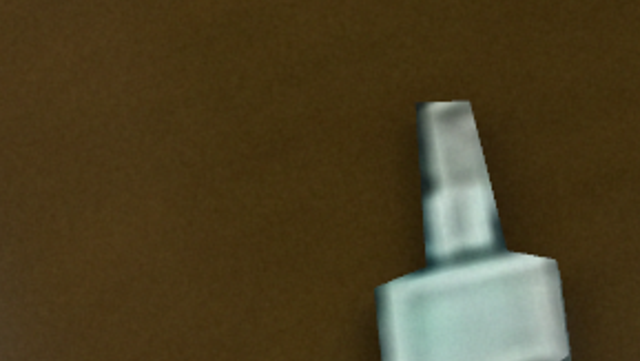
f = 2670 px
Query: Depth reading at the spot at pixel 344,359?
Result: Approximately 35.3cm.
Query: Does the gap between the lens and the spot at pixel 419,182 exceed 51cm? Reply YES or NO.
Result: NO.
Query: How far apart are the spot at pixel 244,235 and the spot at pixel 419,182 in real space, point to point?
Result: Approximately 2.7cm.
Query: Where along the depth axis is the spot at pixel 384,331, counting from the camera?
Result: Approximately 34.9cm.
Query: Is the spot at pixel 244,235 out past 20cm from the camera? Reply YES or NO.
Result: YES.
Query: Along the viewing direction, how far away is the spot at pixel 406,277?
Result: Approximately 36.0cm.
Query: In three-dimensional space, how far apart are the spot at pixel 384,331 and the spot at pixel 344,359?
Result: Approximately 0.8cm.
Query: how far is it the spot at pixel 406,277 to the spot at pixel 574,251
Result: Approximately 2.3cm.
